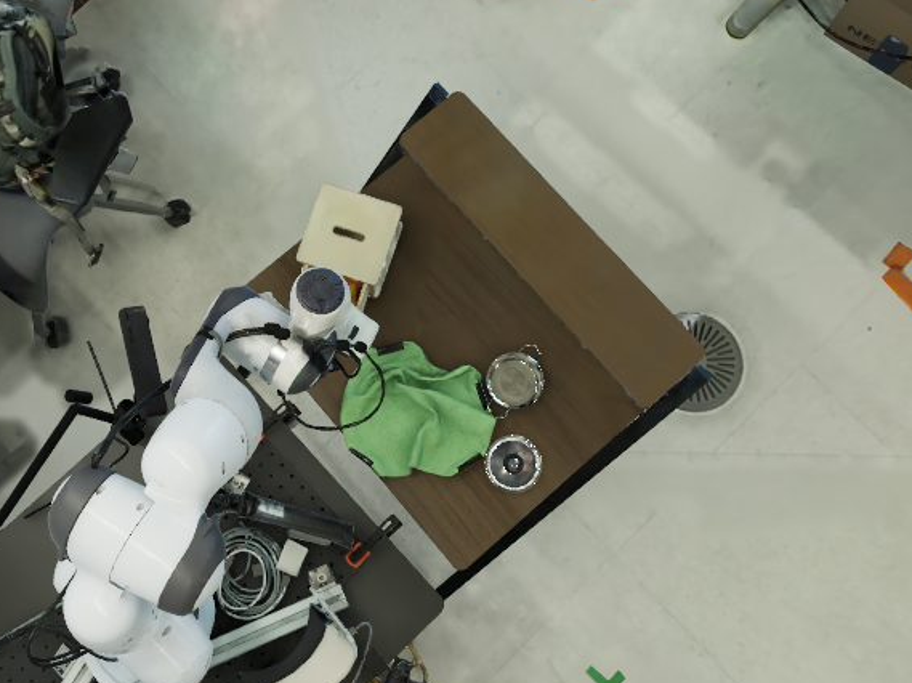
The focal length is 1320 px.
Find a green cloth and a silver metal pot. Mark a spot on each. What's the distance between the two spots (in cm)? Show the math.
Green cloth: pixel (438, 401), depth ≈ 229.3 cm
Silver metal pot: pixel (508, 390), depth ≈ 232.3 cm
Offset in the image plane ≈ 12.7 cm
Depth offset = 232.3 − 229.3 = 3.0 cm
Total distance = √(offset in the image plane² + depth offset²) = √(12.7² + 3.0²) = 13.0 cm
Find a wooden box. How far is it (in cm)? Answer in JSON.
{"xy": [343, 223], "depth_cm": 230.8}
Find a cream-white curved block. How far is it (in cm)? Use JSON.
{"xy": [310, 678], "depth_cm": 203.1}
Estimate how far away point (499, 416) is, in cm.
231.1
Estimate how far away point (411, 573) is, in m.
2.209
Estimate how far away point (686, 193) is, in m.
3.159
